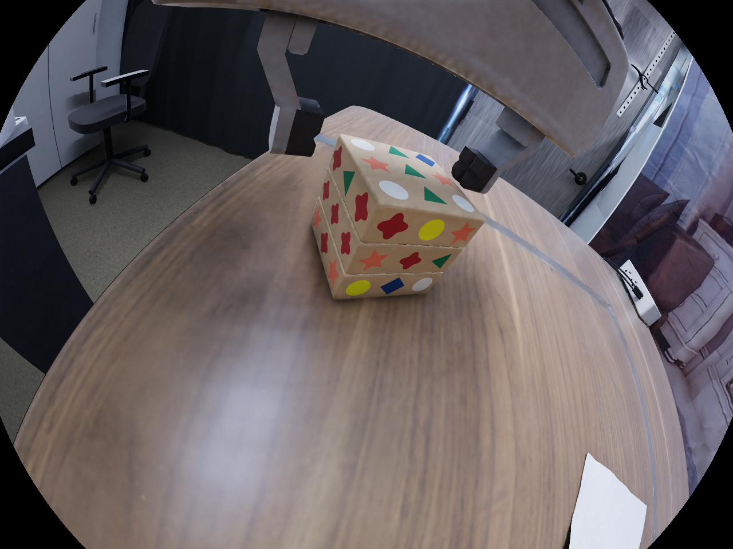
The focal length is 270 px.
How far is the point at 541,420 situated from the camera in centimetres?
11.8

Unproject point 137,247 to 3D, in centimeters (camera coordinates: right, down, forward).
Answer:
(-107.9, -12.6, 95.4)

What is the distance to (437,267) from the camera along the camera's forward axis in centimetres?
13.0

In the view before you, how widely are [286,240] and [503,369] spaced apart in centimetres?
14.0

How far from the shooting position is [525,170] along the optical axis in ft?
4.484

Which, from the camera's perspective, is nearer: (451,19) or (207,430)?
(451,19)

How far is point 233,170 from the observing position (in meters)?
1.567

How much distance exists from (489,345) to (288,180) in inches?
6.54

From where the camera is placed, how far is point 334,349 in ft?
0.353

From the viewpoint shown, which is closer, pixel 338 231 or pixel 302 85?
pixel 338 231

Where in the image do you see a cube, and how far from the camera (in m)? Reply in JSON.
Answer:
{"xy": [400, 238], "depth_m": 0.102}

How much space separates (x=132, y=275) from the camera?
0.089m

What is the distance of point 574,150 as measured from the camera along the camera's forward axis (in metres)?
0.103

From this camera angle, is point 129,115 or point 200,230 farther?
point 129,115

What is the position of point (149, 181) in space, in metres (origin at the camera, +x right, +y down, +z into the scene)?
(-1.342, -0.575, 1.224)

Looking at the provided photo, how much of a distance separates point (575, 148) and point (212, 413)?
0.200 metres

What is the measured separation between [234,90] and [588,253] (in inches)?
77.45

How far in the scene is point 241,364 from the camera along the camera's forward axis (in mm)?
89

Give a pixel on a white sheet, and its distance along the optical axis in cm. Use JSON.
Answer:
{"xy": [591, 480], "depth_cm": 9.4}
